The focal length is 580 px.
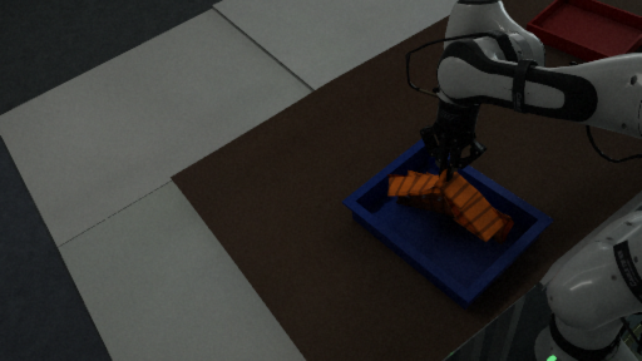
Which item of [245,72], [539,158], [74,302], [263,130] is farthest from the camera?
[74,302]

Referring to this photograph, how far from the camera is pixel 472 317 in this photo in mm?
1192

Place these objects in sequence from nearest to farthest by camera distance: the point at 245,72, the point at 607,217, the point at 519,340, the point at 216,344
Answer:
the point at 216,344
the point at 607,217
the point at 245,72
the point at 519,340

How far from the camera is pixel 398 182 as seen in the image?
1.234 meters

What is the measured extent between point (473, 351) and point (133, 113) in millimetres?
1179

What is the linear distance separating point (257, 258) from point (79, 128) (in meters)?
0.758

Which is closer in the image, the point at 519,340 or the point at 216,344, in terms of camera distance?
the point at 216,344

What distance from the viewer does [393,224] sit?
1358 mm

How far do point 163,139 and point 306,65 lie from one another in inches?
18.91

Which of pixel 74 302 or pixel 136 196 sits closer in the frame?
pixel 136 196

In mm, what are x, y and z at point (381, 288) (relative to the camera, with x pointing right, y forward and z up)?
(132, 1259, -235)

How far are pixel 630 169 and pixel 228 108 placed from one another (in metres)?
1.071

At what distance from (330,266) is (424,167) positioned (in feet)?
1.185

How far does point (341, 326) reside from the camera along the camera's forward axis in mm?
1214

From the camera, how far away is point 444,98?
102.5 cm

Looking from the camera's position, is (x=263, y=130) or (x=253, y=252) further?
(x=263, y=130)

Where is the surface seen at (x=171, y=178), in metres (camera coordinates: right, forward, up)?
(-0.399, 1.545, 0.005)

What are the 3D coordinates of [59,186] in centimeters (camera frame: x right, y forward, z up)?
(-71.0, 157.7, -1.5)

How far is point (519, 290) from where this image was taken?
1219mm

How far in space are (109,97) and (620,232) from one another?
1.464 m

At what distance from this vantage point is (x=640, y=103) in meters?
0.704

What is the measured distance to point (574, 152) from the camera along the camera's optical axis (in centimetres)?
143.9

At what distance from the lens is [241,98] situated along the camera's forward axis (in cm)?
172.1
